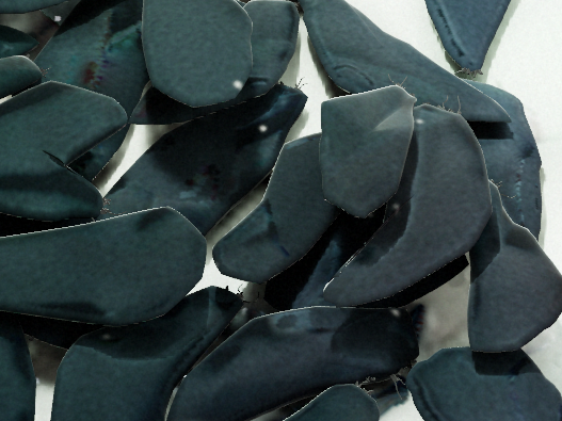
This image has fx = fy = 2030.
### i need the depth for the spot at pixel (417, 143)
The spot at pixel (417, 143) sits about 461 mm away.

### How far does the spot at pixel (370, 242) lie from the point of view of this shot?
Depth: 439 mm.

### Let me check the distance from the spot at pixel (438, 419) to the spot at pixel (368, 403).
I get 17 mm.

### How far does the camera sit from the spot at pixel (438, 419)?
Maybe 419 mm.

### What's the range from the camera to the spot at pixel (351, 271)?
It's 435 mm away.

### I'd like the distance from the camera to the spot at pixel (368, 403).
Roughly 429 mm from the viewpoint.

